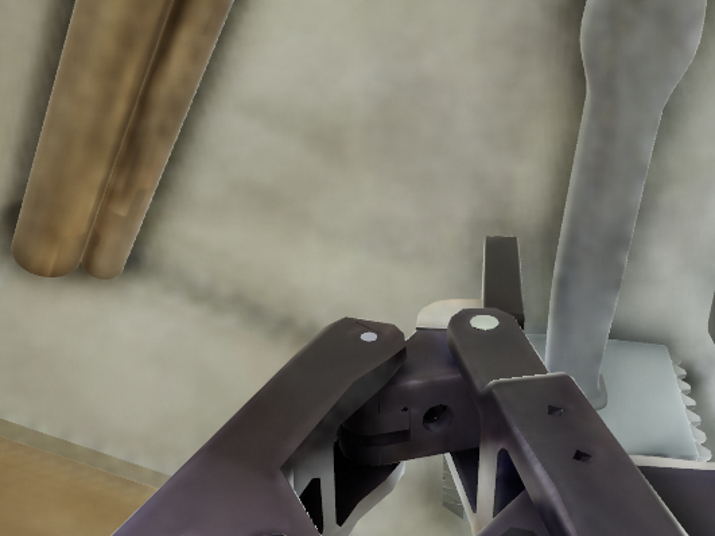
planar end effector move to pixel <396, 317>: 5.1 centimeters to the left and 2.2 centimeters down
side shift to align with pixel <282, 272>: 7.9 centimeters to the left
